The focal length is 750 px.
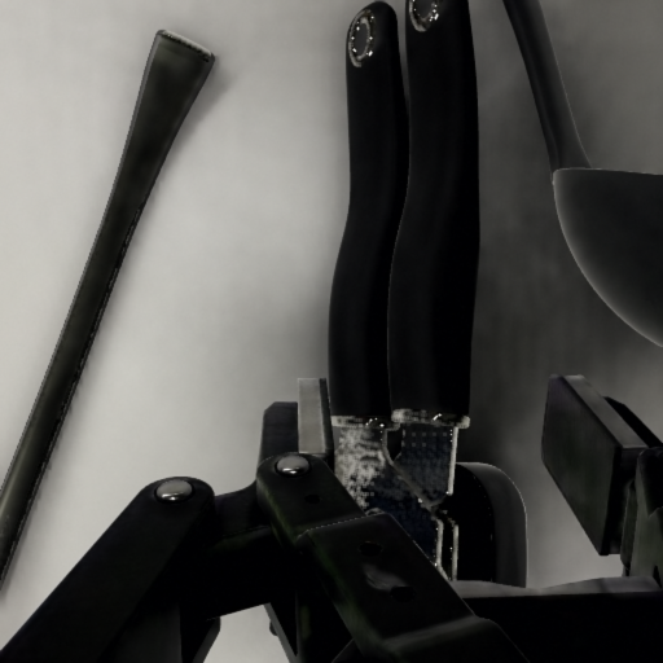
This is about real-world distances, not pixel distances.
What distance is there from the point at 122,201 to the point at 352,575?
0.614 feet

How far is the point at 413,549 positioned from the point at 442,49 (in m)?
0.156

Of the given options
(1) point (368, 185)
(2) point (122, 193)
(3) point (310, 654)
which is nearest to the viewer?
(3) point (310, 654)

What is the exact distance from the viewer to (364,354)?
8.11 inches

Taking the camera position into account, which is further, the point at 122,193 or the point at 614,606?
the point at 122,193

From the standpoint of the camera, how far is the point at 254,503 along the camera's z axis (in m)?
0.120

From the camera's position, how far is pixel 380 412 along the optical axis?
0.203 metres

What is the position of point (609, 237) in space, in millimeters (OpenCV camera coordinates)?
(61, -21, 164)

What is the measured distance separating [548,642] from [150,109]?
0.695 feet

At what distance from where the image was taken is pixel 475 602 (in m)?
0.092

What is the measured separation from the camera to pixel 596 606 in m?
0.091

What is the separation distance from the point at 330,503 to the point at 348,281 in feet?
0.369

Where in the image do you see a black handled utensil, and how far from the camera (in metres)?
(424,254), 0.191 metres

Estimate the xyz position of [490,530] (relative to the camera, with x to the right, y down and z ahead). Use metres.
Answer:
(0.040, 0.050, 0.188)

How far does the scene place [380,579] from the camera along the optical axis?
0.283 feet

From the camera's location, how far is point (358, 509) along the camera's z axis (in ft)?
0.354

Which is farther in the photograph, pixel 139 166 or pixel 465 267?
pixel 139 166

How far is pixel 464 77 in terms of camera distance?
0.202 meters

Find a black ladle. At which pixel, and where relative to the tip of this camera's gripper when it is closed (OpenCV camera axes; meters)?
[601,210], offset (0.036, -0.045, -0.006)
